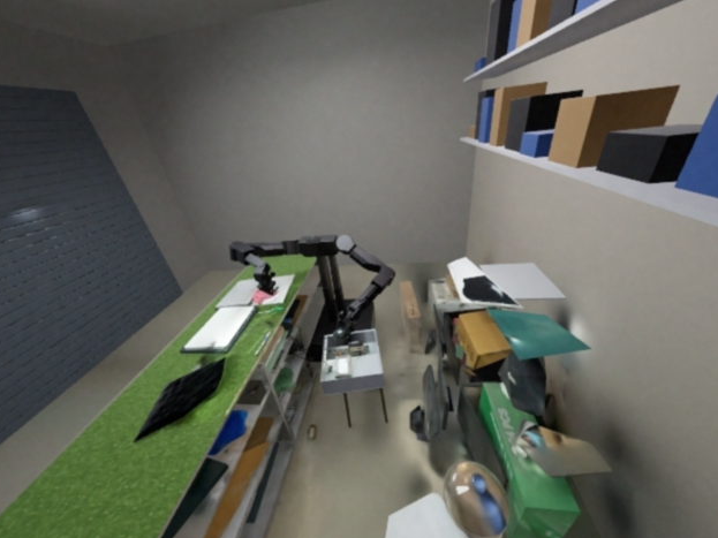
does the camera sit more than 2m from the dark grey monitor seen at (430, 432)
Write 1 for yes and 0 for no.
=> 0
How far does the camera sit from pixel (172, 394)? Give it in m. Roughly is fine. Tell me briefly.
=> From the lens, pixel (172, 394) is about 1.2m away.
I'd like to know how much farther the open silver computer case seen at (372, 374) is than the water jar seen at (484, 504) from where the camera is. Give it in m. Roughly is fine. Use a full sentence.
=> Subtracting the depth of the water jar seen at (484, 504) from that of the open silver computer case seen at (372, 374) gives 0.4m.
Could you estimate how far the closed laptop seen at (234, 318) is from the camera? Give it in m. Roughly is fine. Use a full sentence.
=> In this image, the depth of the closed laptop seen at (234, 318) is roughly 1.6m.
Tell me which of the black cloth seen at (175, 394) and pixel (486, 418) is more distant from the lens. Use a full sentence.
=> Ranking the black cloth seen at (175, 394) and pixel (486, 418) by depth, the farther comes out as pixel (486, 418).
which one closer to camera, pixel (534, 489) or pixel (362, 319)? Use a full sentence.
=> The nearer to the camera, of pixel (534, 489) and pixel (362, 319), is pixel (534, 489).
